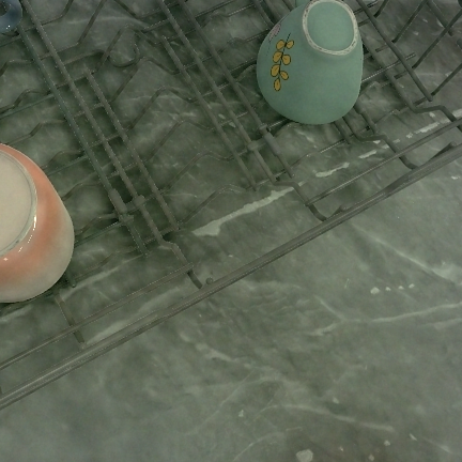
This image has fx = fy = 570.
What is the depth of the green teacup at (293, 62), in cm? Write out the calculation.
Physical size ≈ 8.3 cm
Edge pixels: (256, 62), (362, 62)
Apparent size = 362 - 256 = 106 px
Depth = focal length · physical size / apparent size = 570 · 8.3 / 106 = 44.6 cm
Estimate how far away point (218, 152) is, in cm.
46.2
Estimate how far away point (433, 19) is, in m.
0.528
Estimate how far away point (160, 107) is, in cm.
46.7
